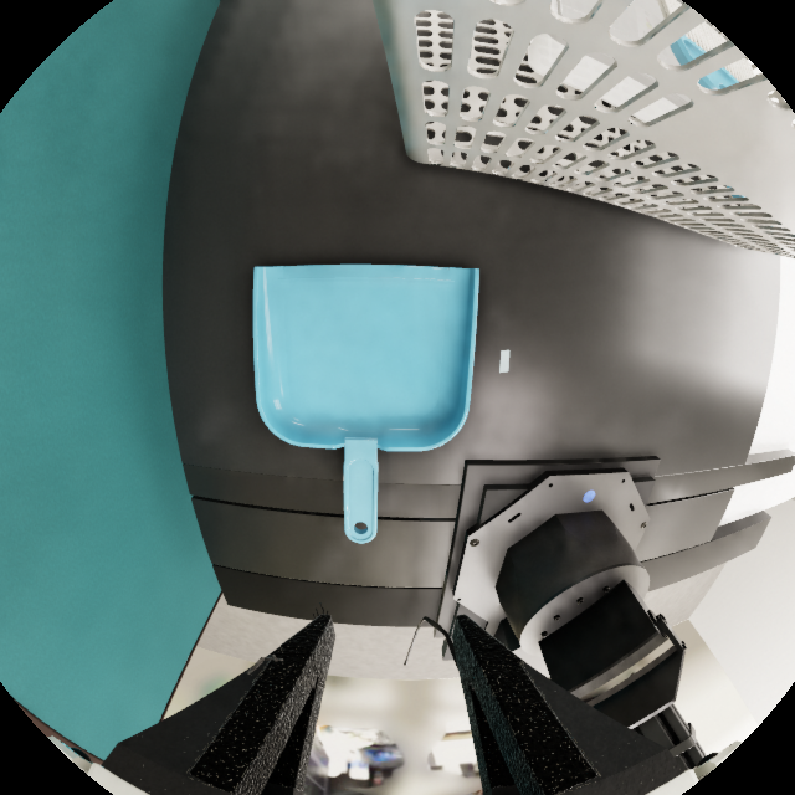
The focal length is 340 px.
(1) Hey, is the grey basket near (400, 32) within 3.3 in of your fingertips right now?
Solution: no
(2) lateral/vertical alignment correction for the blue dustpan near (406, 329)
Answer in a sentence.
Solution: Aiming the tool tip at the blue dustpan near (406, 329) without moving forward requires 0.3 in right and 3.1 in up.
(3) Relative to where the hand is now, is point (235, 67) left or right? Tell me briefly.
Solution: Point (235, 67) lies to the gripper's left.
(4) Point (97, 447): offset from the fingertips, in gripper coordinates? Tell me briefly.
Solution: Go 12.6 in left, 1.0 in down and 6.6 in forward.
